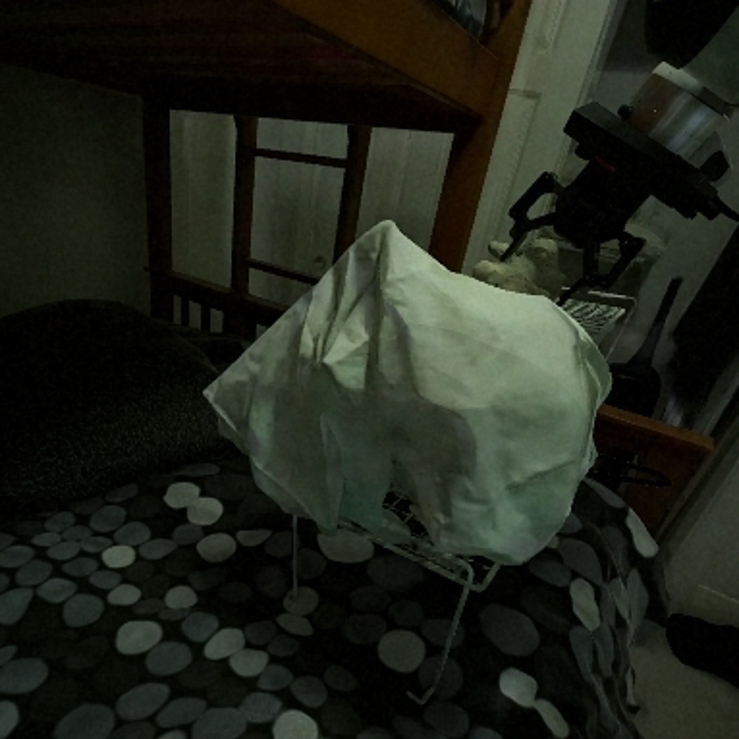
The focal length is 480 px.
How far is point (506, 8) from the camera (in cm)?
85.9
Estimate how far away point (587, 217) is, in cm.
54.5
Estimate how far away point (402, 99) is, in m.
1.010
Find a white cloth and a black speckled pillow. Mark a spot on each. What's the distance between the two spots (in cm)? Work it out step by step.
White cloth: pixel (479, 421), depth ≈ 35.0 cm
Black speckled pillow: pixel (107, 411), depth ≈ 78.5 cm
Gap in the image plane ≈ 46.1 cm
Depth gap = 78.5 − 35.0 = 43.5 cm
Straight-line distance = √(gap in the image plane² + depth gap²) = √(46.1² + 43.5²) = 63.4 cm
